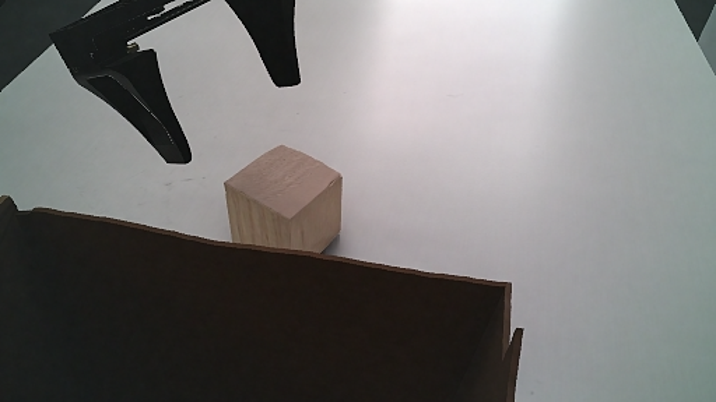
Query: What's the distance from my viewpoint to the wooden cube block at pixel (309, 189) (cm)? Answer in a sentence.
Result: The range from the camera to the wooden cube block at pixel (309, 189) is 40.7 cm.
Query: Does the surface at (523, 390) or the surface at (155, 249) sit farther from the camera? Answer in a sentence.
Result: Between the surface at (523, 390) and the surface at (155, 249), the one lying at greater depth is the surface at (523, 390).
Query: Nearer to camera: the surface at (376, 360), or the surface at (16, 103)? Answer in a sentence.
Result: Comparing how far the surface at (376, 360) and the surface at (16, 103) are from the camera, the nearer is the surface at (376, 360).
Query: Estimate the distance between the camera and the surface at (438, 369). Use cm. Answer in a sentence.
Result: The surface at (438, 369) has a depth from the camera of 18.4 cm.
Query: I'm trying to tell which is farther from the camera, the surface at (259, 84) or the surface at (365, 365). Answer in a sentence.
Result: Of the surface at (259, 84) and the surface at (365, 365), the camera is farther from the surface at (259, 84).
